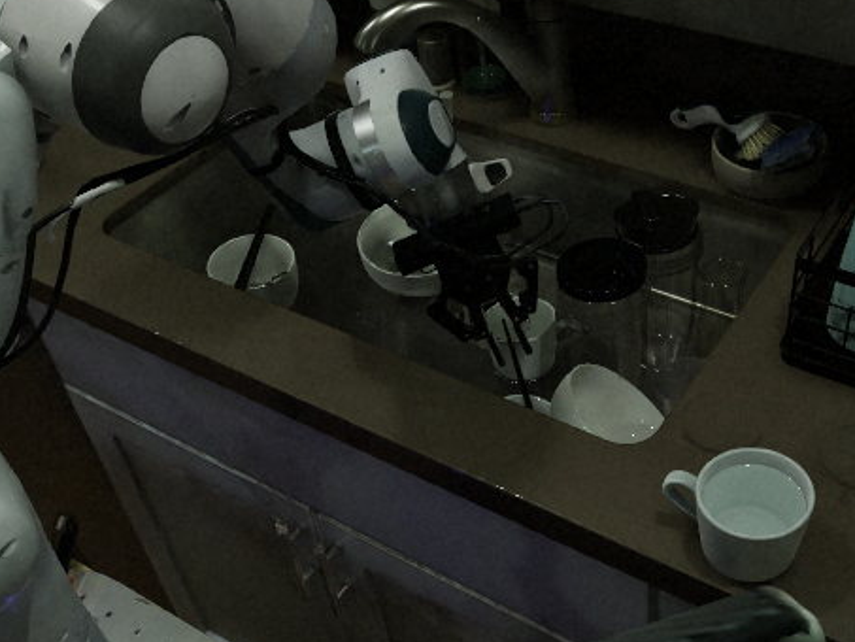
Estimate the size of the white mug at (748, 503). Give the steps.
True size ≈ 9.9 cm
Opposite edges: (717, 456), (789, 564)
Apparent size = √((789 - 717)² + (564 - 456)²) = 130 px
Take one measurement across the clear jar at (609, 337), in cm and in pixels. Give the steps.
True size ≈ 8.6 cm
Opposite edges: (568, 342), (647, 334)
Apparent size = √((647 - 568)² + (342 - 334)²) = 79 px
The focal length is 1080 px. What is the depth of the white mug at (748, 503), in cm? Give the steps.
Distance from the camera = focal length × true size / apparent size = 1080 × 9.9 / 130 = 82.2 cm
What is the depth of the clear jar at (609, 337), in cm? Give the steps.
Distance from the camera = focal length × true size / apparent size = 1080 × 8.6 / 79 = 117.6 cm
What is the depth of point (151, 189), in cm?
132.2
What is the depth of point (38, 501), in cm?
176.7
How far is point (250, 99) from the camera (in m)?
0.827
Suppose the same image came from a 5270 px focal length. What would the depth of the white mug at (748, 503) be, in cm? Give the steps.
Distance from the camera = focal length × true size / apparent size = 5270 × 9.9 / 130 = 401.3 cm
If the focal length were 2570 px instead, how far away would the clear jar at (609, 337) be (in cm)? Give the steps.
Distance from the camera = focal length × true size / apparent size = 2570 × 8.6 / 79 = 279.8 cm
